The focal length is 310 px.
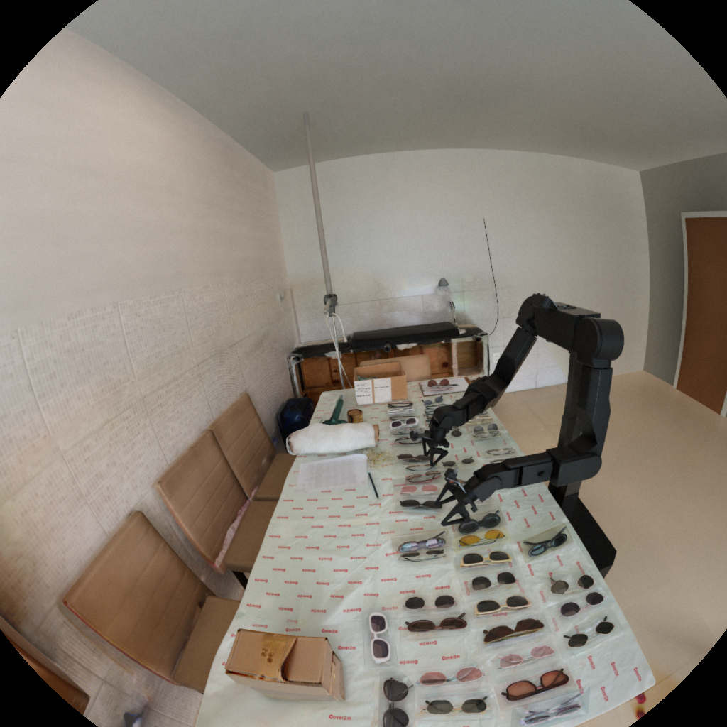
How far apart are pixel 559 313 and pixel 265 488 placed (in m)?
1.63

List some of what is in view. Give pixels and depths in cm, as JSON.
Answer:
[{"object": "white printed sheet", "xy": [356, 473], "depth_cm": 120.1}, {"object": "white frame sunglasses", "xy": [378, 633], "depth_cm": 52.0}, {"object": "small cardboard box", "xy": [265, 660], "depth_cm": 34.8}, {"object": "white roll", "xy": [348, 434], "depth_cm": 136.3}, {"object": "open cardboard box", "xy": [386, 385], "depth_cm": 179.3}, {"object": "dark oval sunglasses", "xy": [560, 613], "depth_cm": 46.3}]

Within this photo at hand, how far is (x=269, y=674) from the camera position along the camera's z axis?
0.32 m

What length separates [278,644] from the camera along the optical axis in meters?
0.38

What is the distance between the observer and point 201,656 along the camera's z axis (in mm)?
618

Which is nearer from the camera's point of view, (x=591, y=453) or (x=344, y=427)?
(x=591, y=453)

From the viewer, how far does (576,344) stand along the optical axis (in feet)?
2.43

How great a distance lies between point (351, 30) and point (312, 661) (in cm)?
211.8

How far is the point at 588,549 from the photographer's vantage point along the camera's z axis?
1.02 m

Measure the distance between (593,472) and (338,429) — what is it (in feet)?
3.51

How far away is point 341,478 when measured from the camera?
118.0 centimetres

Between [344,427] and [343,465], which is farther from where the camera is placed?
[344,427]

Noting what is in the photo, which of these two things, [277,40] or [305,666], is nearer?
[305,666]

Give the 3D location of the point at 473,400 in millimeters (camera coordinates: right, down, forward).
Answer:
(399, 135, 1069)

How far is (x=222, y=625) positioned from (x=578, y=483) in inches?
59.03

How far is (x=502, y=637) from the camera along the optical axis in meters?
0.45

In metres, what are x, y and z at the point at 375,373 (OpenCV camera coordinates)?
(0.081, 0.067, 2.031)

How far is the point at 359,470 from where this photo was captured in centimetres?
122.2
